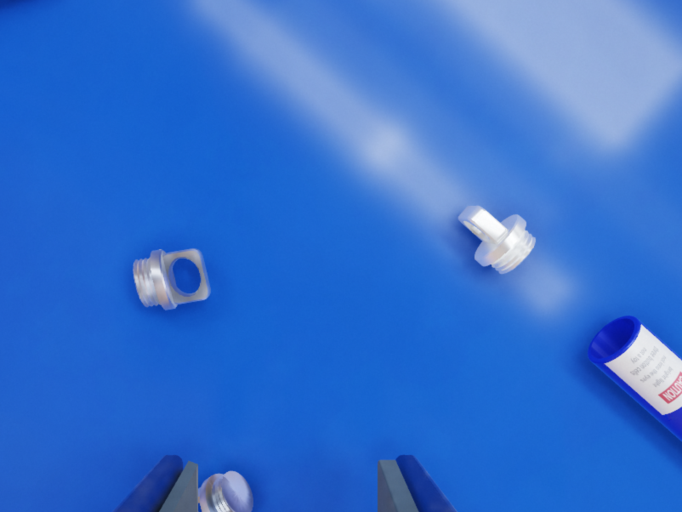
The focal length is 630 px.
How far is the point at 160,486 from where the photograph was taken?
0.305 feet

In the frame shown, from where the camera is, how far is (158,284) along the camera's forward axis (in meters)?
0.124

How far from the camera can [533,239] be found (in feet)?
0.429

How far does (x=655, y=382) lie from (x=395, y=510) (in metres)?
0.070

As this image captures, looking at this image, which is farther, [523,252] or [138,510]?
[523,252]

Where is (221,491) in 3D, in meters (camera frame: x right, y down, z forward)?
(-0.025, 0.049, 0.130)

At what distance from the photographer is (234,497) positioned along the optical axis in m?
0.131

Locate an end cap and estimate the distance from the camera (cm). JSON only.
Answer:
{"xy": [235, 494], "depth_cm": 13.2}

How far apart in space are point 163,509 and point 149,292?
0.050m

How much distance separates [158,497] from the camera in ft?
0.296

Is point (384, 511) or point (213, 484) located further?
point (213, 484)

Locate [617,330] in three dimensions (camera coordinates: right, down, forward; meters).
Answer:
(0.059, 0.016, 0.139)

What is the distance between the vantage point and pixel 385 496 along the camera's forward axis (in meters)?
0.098

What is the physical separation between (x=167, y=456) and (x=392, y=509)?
40 millimetres

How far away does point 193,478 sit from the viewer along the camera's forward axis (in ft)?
0.337

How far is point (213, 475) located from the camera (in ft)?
0.446

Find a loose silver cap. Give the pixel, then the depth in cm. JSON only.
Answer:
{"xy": [159, 273], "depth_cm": 12.4}

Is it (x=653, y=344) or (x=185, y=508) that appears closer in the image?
(x=185, y=508)

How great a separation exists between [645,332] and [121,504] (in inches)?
4.07
